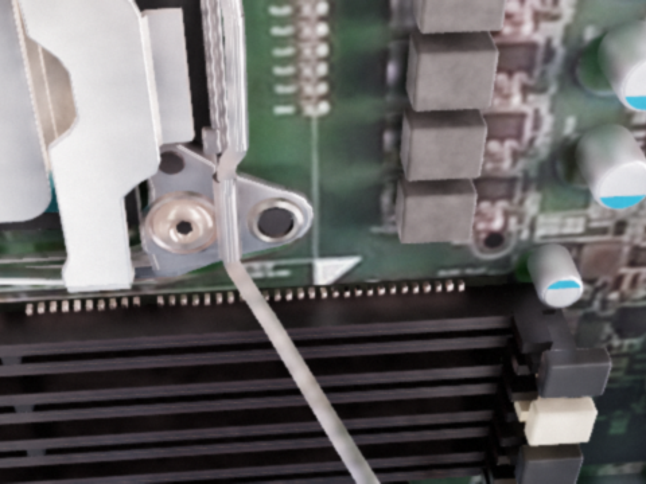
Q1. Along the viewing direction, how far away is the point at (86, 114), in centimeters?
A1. 11.2 cm.

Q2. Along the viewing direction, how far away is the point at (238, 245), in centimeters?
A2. 13.2 cm.

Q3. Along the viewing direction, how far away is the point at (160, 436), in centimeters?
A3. 15.7 cm.

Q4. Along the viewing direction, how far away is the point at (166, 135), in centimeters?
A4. 11.6 cm.

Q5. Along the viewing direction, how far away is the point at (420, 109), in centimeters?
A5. 12.3 cm.

